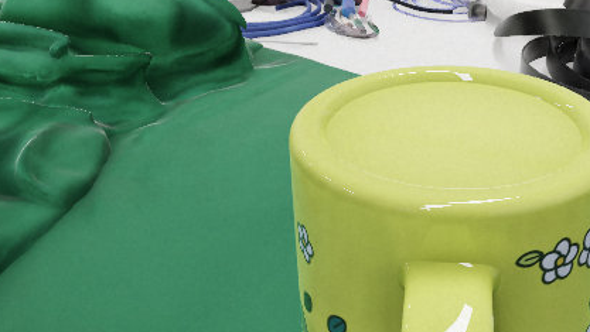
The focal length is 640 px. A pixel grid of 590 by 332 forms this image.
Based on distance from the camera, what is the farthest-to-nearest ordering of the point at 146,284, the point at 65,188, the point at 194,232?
1. the point at 65,188
2. the point at 194,232
3. the point at 146,284

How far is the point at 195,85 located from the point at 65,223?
17.3 cm

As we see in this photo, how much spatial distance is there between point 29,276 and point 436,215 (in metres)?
0.255

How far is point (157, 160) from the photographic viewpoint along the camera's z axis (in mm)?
421

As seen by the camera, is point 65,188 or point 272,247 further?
point 65,188

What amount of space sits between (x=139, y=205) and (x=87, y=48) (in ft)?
0.548

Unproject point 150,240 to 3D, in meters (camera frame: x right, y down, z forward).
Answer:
(-0.069, 0.036, 0.349)

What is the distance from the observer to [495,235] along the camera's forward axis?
0.415 feet

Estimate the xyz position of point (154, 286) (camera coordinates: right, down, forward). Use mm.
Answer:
(-61, 53, 318)

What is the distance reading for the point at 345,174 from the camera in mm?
139

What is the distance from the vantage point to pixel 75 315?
30.5cm

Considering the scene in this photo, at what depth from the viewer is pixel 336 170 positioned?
141mm

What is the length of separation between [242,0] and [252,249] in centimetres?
54.6

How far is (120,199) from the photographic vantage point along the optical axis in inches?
15.07

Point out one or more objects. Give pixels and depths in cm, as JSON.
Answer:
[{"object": "yellow mug", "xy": [457, 171], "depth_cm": 14.2}]

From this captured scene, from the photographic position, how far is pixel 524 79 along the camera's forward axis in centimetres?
17.9

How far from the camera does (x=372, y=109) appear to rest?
17.5 centimetres

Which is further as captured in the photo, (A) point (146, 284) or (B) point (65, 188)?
(B) point (65, 188)
